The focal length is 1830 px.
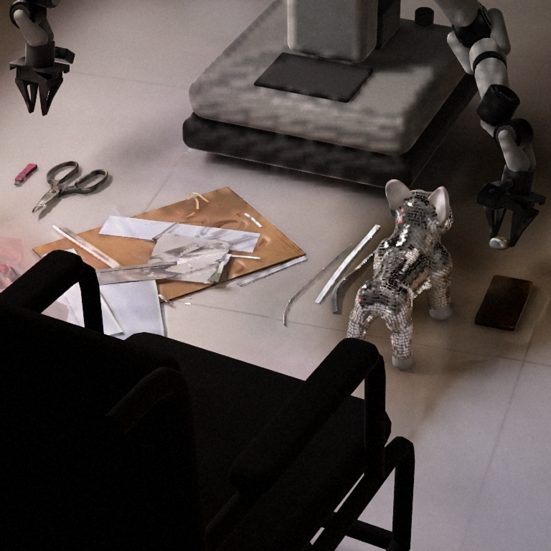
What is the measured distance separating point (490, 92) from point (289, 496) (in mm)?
1437

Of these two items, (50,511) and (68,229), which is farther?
(68,229)

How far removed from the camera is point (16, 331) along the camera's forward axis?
166.2cm

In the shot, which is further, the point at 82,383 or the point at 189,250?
the point at 189,250

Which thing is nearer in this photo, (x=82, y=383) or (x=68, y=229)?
(x=82, y=383)

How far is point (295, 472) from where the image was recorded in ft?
6.763

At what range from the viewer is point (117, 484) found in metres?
1.718

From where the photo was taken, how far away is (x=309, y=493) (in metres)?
2.031

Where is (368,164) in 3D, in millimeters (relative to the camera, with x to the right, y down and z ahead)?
(180, -215, 3539)

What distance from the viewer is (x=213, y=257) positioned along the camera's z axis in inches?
133.27

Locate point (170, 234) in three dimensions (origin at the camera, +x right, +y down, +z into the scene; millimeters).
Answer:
(-199, -78, 3461)

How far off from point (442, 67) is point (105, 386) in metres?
2.161

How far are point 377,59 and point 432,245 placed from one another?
654mm

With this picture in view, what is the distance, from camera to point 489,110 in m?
3.291

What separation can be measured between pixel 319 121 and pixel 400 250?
47.9 cm

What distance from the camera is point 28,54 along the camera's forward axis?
353.7 centimetres

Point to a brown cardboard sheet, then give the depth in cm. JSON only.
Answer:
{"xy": [221, 215], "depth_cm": 353.4}

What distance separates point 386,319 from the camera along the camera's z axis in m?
3.075
